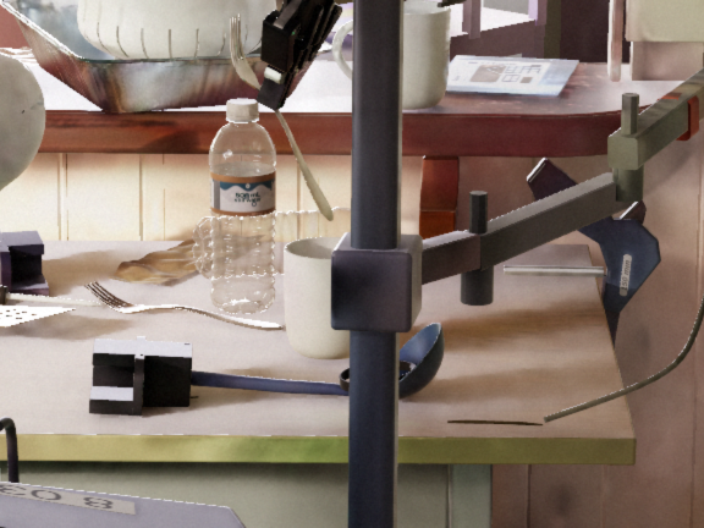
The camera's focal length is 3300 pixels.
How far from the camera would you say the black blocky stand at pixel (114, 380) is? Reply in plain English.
Roughly 9 ft.
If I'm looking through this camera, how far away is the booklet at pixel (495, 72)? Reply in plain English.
The booklet at pixel (495, 72) sits about 11 ft away.
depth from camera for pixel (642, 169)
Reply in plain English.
7 ft from the camera.
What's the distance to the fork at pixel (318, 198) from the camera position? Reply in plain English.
About 10 ft from the camera.
